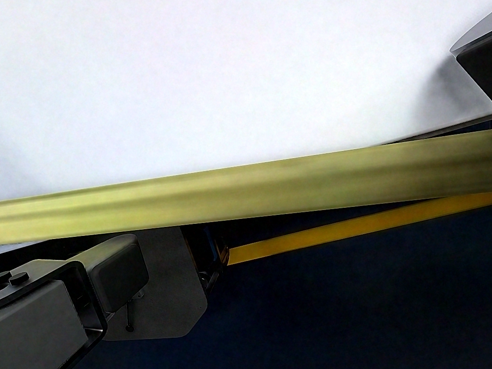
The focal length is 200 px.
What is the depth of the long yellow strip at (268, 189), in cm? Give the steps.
Physical size ≈ 2.3 cm
Edge pixels: (265, 162), (271, 215)
Size in the image = √((271 - 265)² + (215 - 162)²) = 53 px
Distance = focal length × physical size / size in the image = 200 × 2.3 / 53 = 8.7 cm
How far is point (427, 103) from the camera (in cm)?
7.2
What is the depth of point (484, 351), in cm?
109.6
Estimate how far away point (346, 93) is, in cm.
7.4
